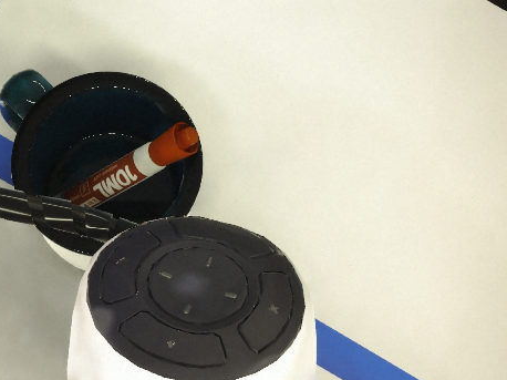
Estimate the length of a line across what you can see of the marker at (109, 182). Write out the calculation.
True size ≈ 1.6 cm
Edge pixels: (102, 169), (116, 194)
Apparent size = √((116 − 102)² + (194 − 169)²) = 29 px
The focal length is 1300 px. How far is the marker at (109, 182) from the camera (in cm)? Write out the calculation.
Distance from the camera = focal length × true size / apparent size = 1300 × 1.6 / 29 = 71.7 cm
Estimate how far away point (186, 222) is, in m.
0.425
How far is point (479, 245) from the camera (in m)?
0.802
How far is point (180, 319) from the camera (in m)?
0.393
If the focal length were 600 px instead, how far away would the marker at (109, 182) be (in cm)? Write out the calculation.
Distance from the camera = focal length × true size / apparent size = 600 × 1.6 / 29 = 33.1 cm
